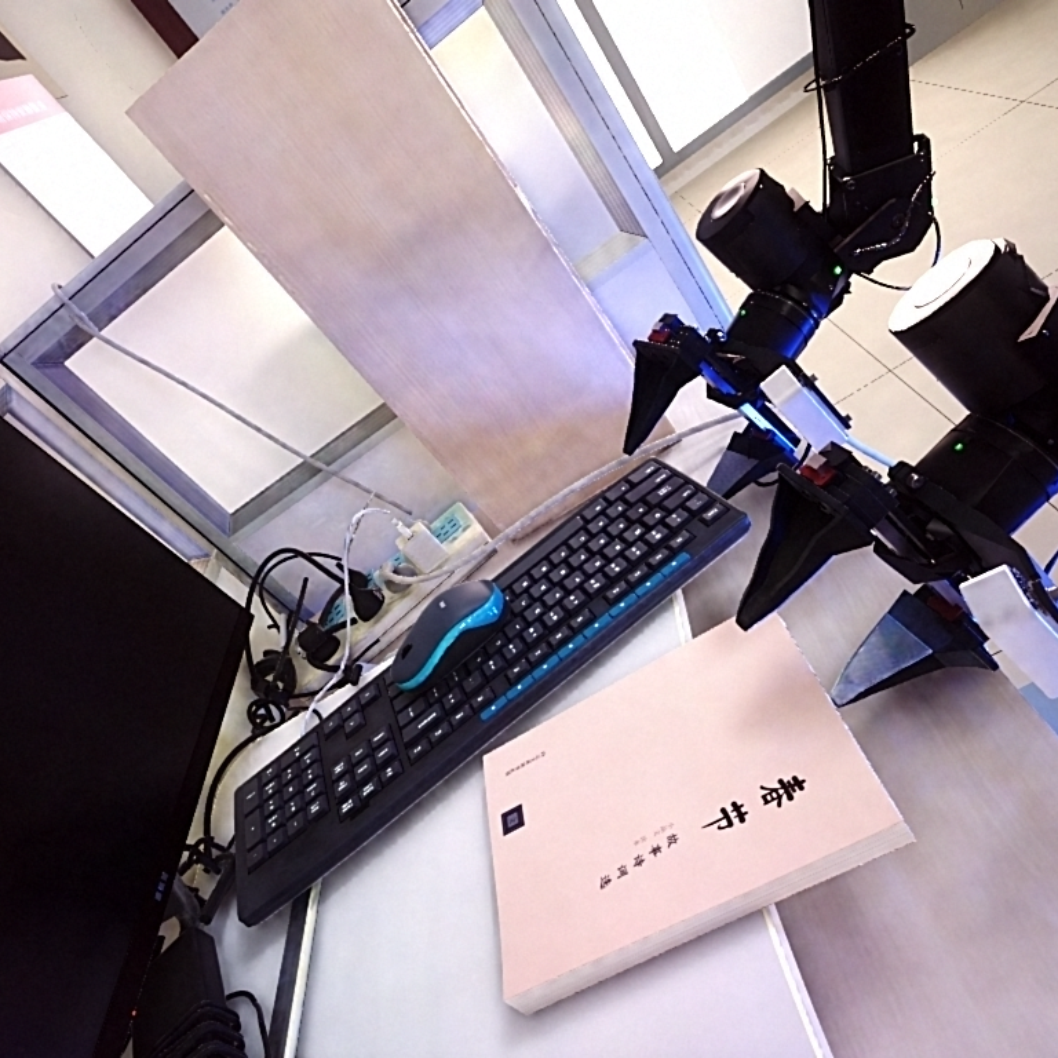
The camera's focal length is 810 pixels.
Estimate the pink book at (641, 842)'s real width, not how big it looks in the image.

21.0 cm

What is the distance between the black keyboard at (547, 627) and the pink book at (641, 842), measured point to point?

19.2 cm

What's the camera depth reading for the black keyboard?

58.8 cm

